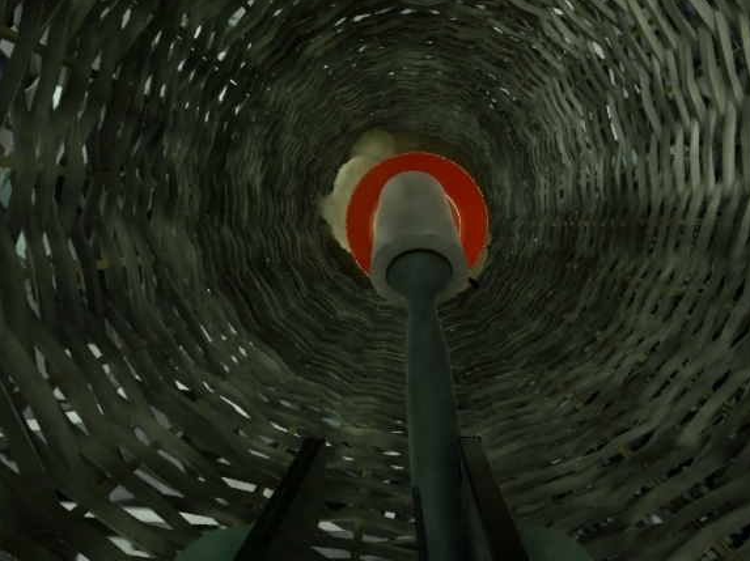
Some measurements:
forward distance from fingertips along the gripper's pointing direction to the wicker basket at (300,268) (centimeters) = 12.3
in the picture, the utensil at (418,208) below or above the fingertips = above
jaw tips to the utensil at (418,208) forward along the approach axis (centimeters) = 8.0
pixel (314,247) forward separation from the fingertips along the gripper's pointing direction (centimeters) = 16.4
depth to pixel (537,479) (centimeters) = 10.3
